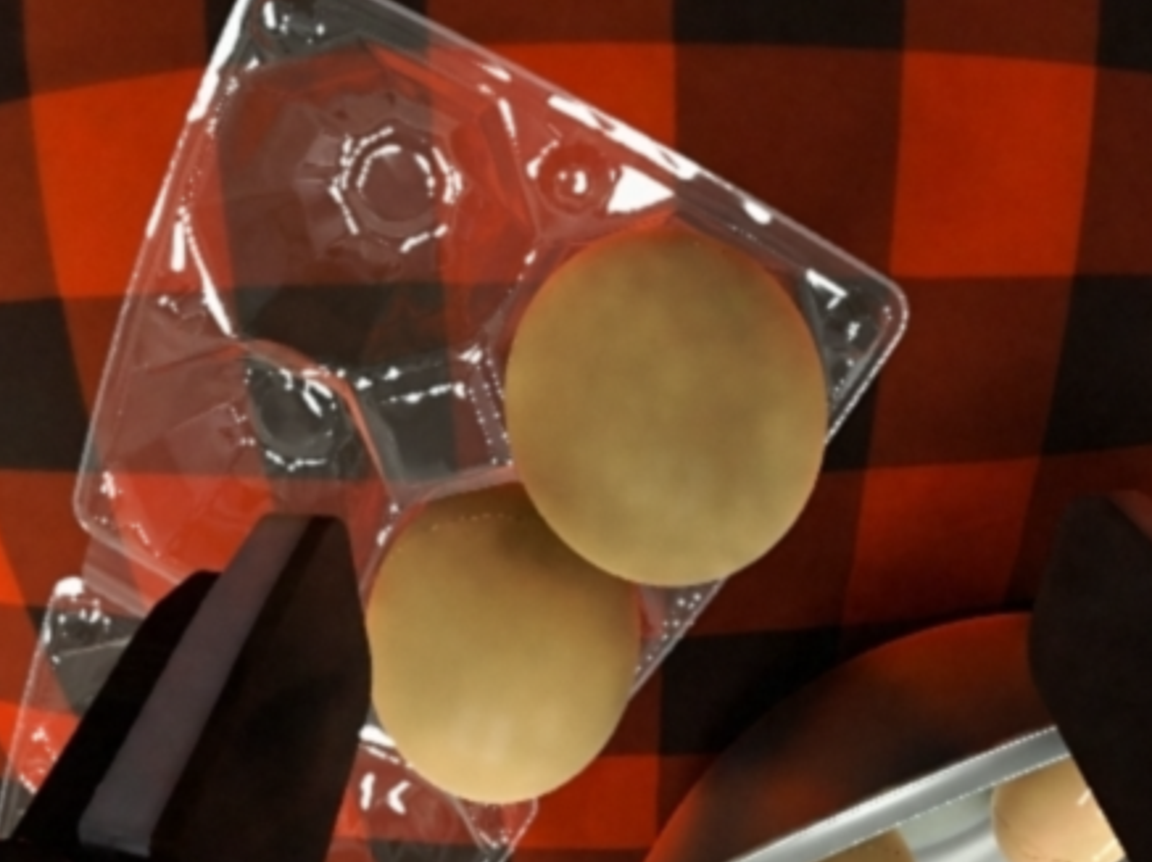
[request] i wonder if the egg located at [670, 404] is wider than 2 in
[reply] No.
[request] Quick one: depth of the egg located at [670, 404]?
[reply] 8.7 cm.
